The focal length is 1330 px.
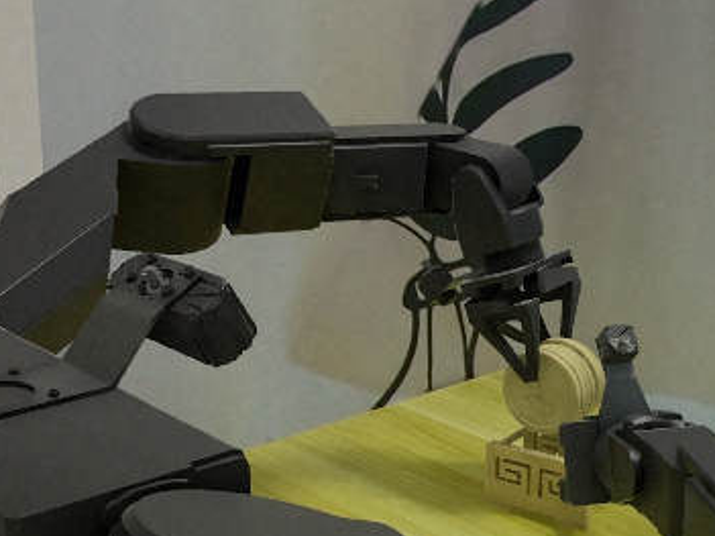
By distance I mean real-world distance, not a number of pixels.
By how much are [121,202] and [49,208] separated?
10.7 centimetres

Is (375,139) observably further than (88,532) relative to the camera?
Yes

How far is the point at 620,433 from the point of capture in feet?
3.294

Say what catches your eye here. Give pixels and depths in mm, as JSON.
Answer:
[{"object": "tan wooden coaster", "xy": [542, 396], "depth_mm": 1183}]

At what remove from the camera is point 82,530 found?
1.776ft

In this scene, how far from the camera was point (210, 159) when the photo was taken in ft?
3.510

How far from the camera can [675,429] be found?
97.4 centimetres

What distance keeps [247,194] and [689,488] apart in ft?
1.432

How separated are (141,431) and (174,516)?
0.106 metres

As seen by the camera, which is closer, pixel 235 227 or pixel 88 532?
pixel 88 532

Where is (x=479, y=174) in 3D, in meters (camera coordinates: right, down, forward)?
(0.107, -0.082, 1.160)

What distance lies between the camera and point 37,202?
0.967 metres

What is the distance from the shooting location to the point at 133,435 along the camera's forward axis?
604 mm

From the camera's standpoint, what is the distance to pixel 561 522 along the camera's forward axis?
1.182 m

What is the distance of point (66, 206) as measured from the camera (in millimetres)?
970

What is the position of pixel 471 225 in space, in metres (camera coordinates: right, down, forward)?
(0.101, -0.038, 1.175)

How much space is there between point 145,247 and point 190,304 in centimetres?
43.2

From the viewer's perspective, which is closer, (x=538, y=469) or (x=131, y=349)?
(x=131, y=349)
